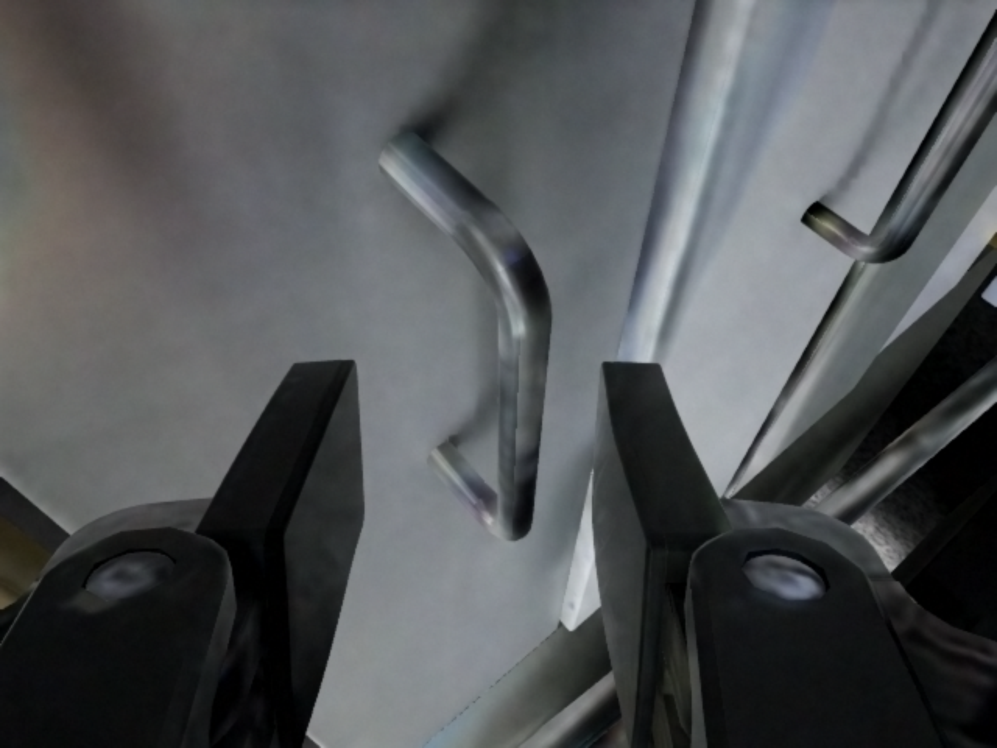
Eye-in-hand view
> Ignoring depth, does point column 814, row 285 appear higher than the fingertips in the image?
Yes.
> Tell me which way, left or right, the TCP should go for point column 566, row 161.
To bring the tool in line with point column 566, row 161, nudge it right.
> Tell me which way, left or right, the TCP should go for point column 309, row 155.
To bring the tool in line with point column 309, row 155, nudge it left.
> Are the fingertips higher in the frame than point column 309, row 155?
No.
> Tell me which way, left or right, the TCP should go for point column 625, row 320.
To bring the tool in line with point column 625, row 320, nudge it right.
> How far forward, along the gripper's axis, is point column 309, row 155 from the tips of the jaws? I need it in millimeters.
The gripper's remaining advance to be level with point column 309, row 155 is 31 mm.
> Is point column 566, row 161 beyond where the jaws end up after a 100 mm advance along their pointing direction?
no
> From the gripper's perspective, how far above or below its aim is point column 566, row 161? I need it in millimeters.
From the hand camera's perspective, point column 566, row 161 is offset from the gripper centerline by 21 mm up.
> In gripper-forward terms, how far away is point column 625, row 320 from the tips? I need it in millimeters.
The gripper's remaining advance to be level with point column 625, row 320 is 147 mm.
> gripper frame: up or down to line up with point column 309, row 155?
In the gripper's frame, pointing straight at point column 309, row 155 requires the gripper to move up.
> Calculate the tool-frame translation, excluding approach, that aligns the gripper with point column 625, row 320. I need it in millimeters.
The in-plane displacement from the gripper axis to point column 625, row 320 amounts to 41 mm right and 37 mm down.
